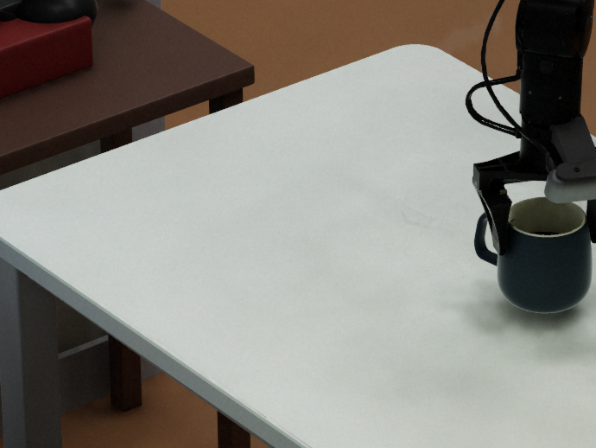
(1) Measure how far the spot at (55,103) and the dark blue mug at (553,283) are from each other.
Solution: roughly 3.2 feet
(2) Looking at this photo, is the dark blue mug at (553,283) or the spot at (95,9) farther from where the picture was taken?
Solution: the spot at (95,9)
(3) 8.1 feet — is the spot at (2,33) closer than that to the camera? Return a boolean.
Solution: false
